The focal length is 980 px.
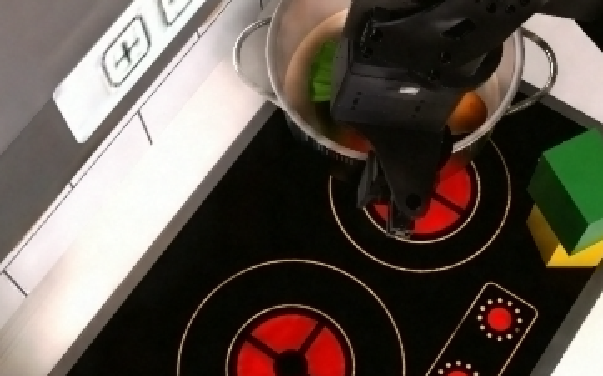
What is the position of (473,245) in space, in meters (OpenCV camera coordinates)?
(0.085, 0.028, 0.478)

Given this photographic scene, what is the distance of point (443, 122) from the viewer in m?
0.375

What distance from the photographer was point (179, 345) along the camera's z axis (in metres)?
0.464

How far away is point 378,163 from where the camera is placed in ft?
1.277

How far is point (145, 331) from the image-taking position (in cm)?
46.7

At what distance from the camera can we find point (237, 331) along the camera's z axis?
465 mm

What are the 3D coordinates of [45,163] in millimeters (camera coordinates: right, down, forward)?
(-54, -5, 208)

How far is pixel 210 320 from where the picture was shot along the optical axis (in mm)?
468

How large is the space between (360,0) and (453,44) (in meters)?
0.033

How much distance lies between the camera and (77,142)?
21.5cm

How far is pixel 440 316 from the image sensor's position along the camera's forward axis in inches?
18.26
